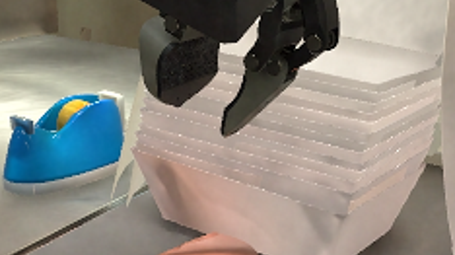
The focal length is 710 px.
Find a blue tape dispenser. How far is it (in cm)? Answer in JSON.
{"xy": [53, 158], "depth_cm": 56.5}
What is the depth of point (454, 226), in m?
0.48
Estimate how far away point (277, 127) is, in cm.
46.4
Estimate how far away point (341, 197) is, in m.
0.45
